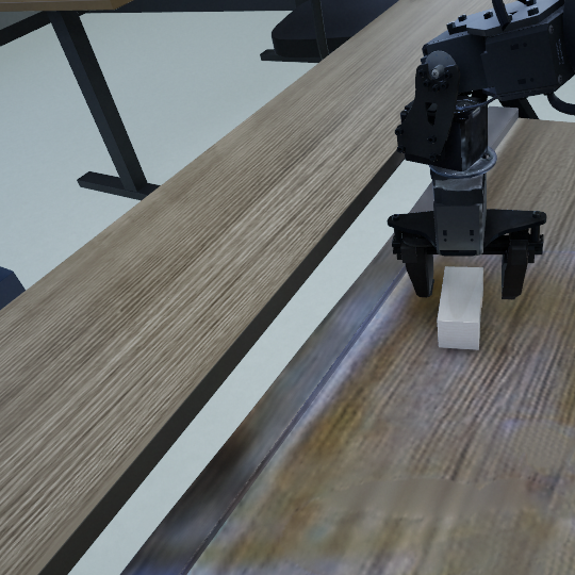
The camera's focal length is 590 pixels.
Tell me how far into the scene the spot at [124, 332] sits, measured from the camera.
31.9 cm.
In three-dimensional space, how far apart are the spot at [368, 527] and the spot at [45, 439]?
19.1 cm.
What's the z-distance of the spot at [452, 255] from the camera?
36.8 cm.
Tell me how far it is between the spot at [452, 255] and the spot at [413, 222].
4.5 cm.
Which object has the greater depth, the spot at [430, 362] or the spot at [302, 54]?
The spot at [302, 54].
Please give distance of the spot at [430, 362] from the spot at [124, 332].
22.7 cm.
